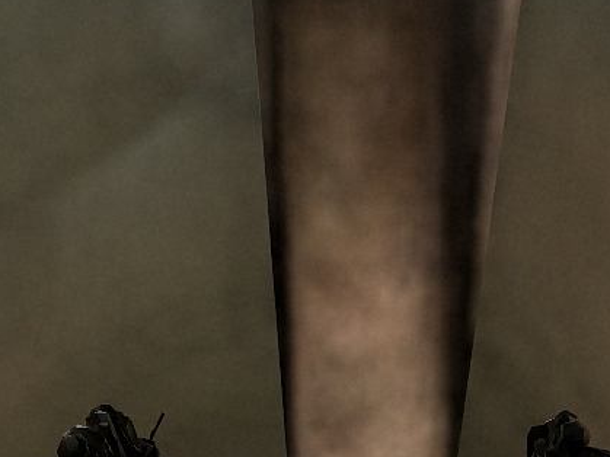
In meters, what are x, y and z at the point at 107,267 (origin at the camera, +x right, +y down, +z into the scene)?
(-0.036, 0.007, 0.193)

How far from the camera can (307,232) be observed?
6.6cm

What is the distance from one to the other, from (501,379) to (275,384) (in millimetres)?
42

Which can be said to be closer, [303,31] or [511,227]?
[303,31]

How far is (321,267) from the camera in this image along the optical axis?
0.067m

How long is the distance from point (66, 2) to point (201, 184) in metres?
0.039

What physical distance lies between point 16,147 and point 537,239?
0.095 metres

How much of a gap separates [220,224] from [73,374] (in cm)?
4.0

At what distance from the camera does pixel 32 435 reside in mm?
201

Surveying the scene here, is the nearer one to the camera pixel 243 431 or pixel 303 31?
pixel 303 31

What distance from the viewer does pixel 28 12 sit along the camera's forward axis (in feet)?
0.600

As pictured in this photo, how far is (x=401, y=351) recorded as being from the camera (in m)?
0.071

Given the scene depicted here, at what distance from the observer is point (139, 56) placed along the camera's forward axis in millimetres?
184

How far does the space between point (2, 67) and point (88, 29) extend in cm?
1.6

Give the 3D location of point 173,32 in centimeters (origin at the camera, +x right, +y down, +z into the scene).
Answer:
(-2.3, -3.4, 18.3)

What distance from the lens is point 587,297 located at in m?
0.194

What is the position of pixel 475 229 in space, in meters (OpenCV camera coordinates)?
(0.011, 0.000, 0.066)

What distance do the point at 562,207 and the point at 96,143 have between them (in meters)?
0.084

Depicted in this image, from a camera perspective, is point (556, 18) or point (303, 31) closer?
point (303, 31)

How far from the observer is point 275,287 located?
69 millimetres

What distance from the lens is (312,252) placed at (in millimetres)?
66
